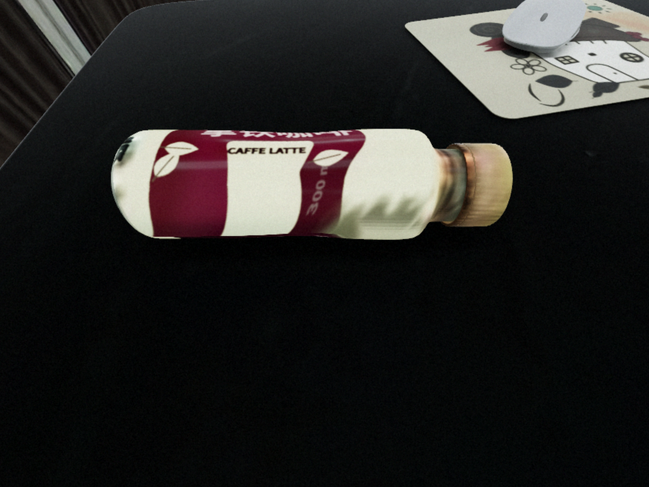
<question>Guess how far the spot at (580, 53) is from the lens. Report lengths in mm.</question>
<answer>244 mm</answer>
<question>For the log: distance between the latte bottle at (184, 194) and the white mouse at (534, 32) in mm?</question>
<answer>334 mm</answer>
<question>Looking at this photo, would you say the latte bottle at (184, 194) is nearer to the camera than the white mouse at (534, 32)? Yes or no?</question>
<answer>yes</answer>
